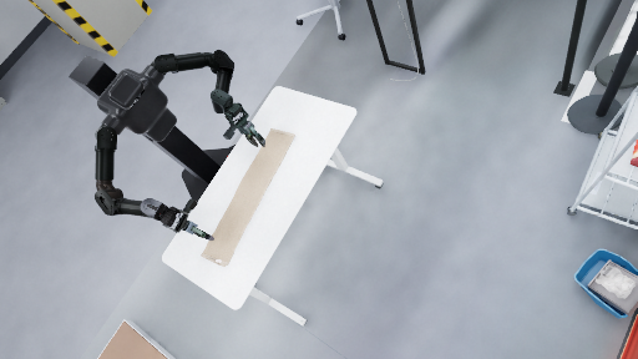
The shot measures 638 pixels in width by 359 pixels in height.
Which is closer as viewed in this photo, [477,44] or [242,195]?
[242,195]

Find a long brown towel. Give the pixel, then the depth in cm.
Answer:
(241, 211), 229.5 cm

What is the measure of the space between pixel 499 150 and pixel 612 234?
0.789m

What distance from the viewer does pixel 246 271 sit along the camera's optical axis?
7.002ft

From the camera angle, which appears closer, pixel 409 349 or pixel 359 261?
pixel 409 349

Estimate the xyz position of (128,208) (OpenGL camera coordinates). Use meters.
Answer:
(-0.915, -0.141, -2.118)

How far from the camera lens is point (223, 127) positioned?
3.732 meters

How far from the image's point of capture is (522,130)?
283.6 cm

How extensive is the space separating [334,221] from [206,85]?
6.371 ft

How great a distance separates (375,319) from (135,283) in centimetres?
185.1

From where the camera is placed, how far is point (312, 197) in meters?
3.130

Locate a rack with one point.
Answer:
[616,186]

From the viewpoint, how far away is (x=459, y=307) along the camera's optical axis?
2.482 metres

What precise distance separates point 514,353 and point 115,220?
309.2 cm

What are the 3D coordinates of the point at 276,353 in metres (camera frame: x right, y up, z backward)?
(-0.265, -1.070, -2.708)

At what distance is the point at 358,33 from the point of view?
3.715 meters

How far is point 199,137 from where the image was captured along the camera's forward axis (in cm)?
377.2

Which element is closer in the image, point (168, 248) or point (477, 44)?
point (168, 248)

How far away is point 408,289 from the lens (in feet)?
8.592

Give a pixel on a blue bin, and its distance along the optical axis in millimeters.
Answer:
(583, 274), 2338 millimeters
